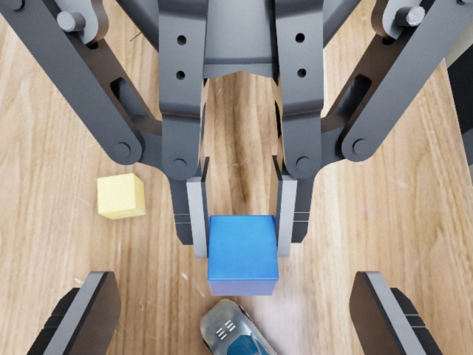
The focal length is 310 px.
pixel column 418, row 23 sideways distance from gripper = right by 5 cm
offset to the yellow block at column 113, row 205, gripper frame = left by 8 cm, down by 3 cm and forward by 9 cm
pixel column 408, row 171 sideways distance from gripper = right by 14 cm
